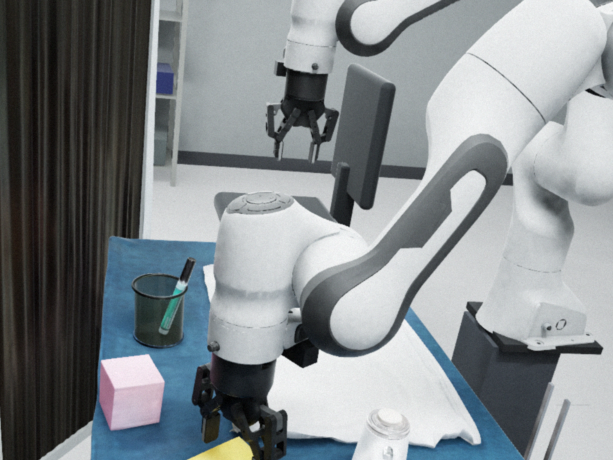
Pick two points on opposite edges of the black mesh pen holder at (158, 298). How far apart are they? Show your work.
True size ≈ 12.8 cm
Edges: (159, 273), (159, 348)
Size in the image = 348 - 273 = 75 px
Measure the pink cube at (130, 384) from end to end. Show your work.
True size ≈ 9.6 cm
Edges: (127, 357), (136, 426)
Size in the image = sqrt((136 - 127)^2 + (426 - 357)^2) = 70 px
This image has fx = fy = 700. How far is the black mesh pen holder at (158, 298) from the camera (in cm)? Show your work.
Distance from the camera = focal length * true size / size in the image = 700 * 12.8 / 75 = 119.5 cm
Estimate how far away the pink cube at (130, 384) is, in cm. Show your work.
Distance from the camera = focal length * true size / size in the image = 700 * 9.6 / 70 = 96.0 cm
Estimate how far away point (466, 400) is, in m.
1.12
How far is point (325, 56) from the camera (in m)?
1.22
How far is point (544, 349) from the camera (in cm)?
129.9
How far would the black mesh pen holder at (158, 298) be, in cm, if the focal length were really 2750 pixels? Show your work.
Distance from the camera = focal length * true size / size in the image = 2750 * 12.8 / 75 = 469.3 cm
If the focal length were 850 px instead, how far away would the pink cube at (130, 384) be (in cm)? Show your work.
Distance from the camera = focal length * true size / size in the image = 850 * 9.6 / 70 = 116.6 cm
